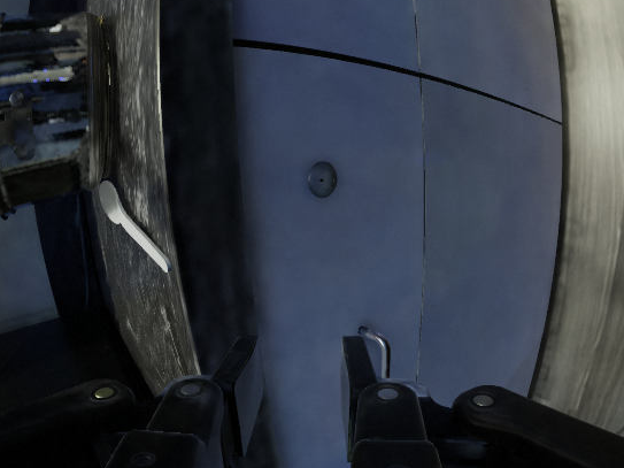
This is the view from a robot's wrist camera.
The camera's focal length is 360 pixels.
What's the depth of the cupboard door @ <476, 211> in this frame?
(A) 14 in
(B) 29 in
A
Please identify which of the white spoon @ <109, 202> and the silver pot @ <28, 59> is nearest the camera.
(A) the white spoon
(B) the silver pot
B
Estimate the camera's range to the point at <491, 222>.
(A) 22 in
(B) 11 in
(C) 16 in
C
